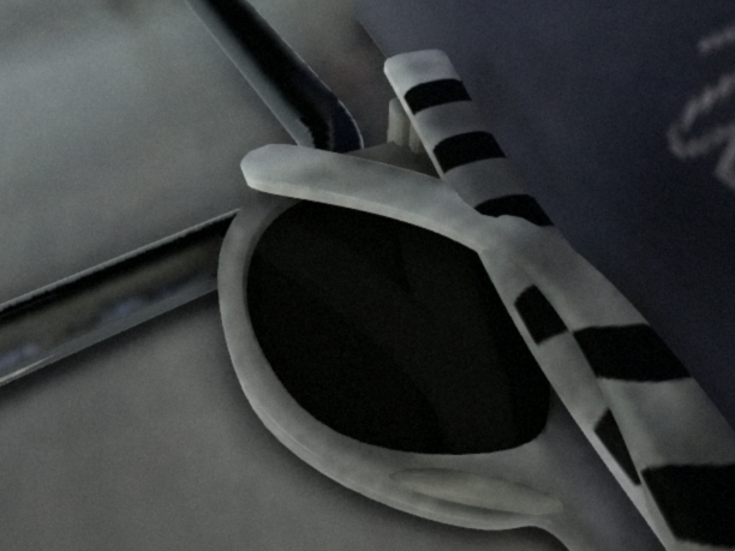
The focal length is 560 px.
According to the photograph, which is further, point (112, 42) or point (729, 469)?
point (112, 42)

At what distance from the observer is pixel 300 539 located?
0.061 meters

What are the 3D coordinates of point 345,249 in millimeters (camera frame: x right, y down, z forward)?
(-4, -4, 78)

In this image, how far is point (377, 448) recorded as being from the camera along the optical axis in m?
0.062

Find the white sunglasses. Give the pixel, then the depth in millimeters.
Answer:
(585, 427), 45 millimeters

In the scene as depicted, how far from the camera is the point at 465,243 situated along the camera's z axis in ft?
0.190

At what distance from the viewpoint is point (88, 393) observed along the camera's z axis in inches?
2.86

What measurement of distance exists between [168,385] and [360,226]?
0.035m

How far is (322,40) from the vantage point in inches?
5.63

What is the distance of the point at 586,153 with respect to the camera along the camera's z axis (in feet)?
0.232

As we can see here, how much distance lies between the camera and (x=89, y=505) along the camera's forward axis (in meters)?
0.062

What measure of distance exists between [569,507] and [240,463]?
3.7 centimetres

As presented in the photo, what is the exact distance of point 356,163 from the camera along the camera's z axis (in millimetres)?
68

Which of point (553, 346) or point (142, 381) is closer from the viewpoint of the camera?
point (553, 346)

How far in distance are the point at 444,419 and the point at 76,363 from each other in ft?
0.170

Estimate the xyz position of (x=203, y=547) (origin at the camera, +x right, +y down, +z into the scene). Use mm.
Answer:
(-18, 30, 60)

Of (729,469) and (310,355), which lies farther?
(310,355)
